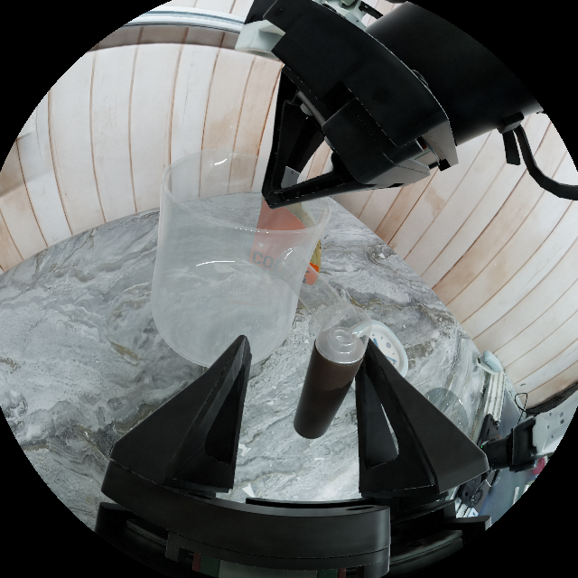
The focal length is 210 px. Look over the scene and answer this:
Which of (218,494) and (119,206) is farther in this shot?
(119,206)

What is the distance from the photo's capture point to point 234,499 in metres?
0.133

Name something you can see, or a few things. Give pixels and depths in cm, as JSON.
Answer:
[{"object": "pale blue stapler", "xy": [484, 364], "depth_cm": 33.9}]

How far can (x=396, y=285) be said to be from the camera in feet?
1.357

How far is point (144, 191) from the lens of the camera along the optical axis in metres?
0.315

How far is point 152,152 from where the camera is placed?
27.3cm

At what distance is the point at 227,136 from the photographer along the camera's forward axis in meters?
0.346

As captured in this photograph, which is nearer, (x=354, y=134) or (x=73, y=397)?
(x=354, y=134)

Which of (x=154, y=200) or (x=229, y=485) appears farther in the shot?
(x=154, y=200)

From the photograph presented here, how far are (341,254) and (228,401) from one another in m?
0.380

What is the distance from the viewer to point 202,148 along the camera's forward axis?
334 millimetres

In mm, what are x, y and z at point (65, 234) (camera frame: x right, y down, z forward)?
(-423, -103, 238)

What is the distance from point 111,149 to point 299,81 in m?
0.374

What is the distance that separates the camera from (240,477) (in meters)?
0.151

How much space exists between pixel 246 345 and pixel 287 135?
0.341ft

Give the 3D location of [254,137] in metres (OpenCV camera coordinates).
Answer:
(-0.076, -0.330, 0.384)

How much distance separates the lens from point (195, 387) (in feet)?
0.201

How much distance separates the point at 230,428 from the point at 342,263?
0.365 m
